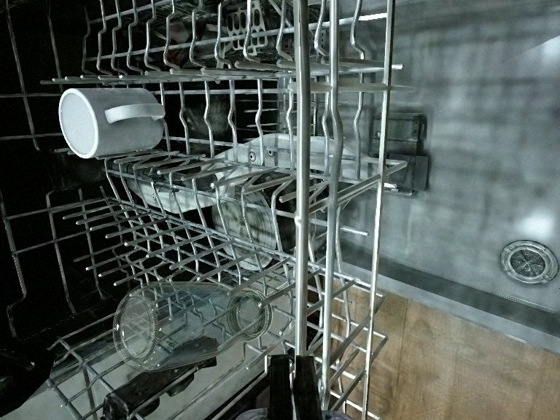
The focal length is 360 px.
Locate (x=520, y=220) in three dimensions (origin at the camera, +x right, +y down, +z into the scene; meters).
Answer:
(0.391, 0.017, 0.586)

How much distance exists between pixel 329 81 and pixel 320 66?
0.102m

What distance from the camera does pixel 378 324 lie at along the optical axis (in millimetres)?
1051

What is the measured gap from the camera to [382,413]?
1.122 m

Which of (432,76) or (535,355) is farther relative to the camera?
(535,355)

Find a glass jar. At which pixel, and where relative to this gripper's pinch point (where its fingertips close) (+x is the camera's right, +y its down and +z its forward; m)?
[152,324], offset (-0.107, 0.023, 0.140)

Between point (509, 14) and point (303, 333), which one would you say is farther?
point (509, 14)

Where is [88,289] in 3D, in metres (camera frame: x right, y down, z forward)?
(-0.379, 0.158, 0.714)

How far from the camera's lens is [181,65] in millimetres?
714

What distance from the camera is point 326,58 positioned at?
21.3 cm

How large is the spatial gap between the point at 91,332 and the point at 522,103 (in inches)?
31.37

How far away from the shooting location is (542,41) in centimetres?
51.4

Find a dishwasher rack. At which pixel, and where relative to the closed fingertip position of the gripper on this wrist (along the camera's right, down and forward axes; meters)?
(197, 186), offset (-0.107, -0.098, 0.303)

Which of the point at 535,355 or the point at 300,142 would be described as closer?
the point at 300,142

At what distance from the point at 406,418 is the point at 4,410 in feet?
4.036

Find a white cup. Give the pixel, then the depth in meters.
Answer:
[114,119], 0.408 meters

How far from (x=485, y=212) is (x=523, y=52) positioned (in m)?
0.252

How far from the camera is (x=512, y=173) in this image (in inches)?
22.72

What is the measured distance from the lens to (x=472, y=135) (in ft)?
1.979

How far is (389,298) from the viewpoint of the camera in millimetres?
1008
